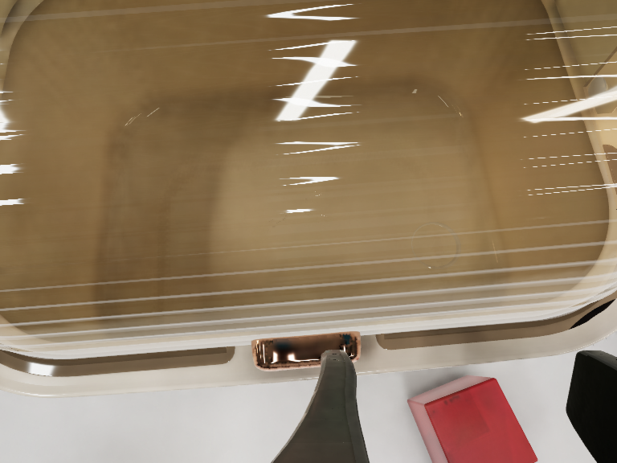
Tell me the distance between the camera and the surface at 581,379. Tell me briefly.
Roughly 113 mm.
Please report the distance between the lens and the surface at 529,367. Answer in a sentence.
Its depth is about 306 mm.
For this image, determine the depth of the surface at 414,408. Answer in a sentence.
Its depth is about 280 mm.
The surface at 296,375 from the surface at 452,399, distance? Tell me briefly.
About 127 mm apart.
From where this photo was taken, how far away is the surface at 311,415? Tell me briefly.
About 80 mm from the camera.
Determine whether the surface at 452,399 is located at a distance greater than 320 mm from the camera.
no
